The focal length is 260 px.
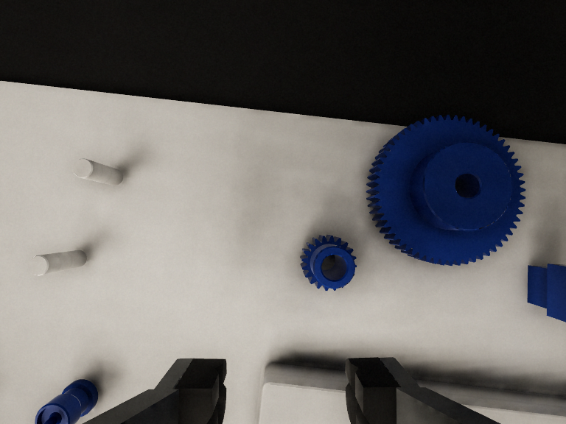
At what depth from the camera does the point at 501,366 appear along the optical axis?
0.11 m

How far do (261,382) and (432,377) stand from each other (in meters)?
0.07

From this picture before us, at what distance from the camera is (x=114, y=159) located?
4.57 inches

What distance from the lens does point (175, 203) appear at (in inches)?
4.53

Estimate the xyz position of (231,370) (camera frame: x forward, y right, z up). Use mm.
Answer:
(112, -23, -69)

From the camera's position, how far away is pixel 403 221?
0.10 meters

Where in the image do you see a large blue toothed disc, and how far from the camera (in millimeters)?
(424, 199), 95 millimeters

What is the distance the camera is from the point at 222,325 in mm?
113

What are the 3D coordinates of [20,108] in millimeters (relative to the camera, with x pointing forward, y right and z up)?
(117, -120, 47)

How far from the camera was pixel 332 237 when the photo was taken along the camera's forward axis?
104 millimetres

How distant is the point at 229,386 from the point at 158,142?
0.371ft

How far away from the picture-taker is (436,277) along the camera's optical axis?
0.11 metres

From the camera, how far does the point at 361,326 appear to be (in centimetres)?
11.3

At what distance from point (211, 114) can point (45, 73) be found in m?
0.09

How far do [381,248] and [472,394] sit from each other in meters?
0.07

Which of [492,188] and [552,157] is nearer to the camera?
[492,188]

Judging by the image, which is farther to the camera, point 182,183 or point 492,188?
point 182,183

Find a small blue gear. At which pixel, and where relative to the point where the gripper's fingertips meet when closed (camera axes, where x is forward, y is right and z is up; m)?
(342, 269), offset (0.017, 0.022, 0.031)
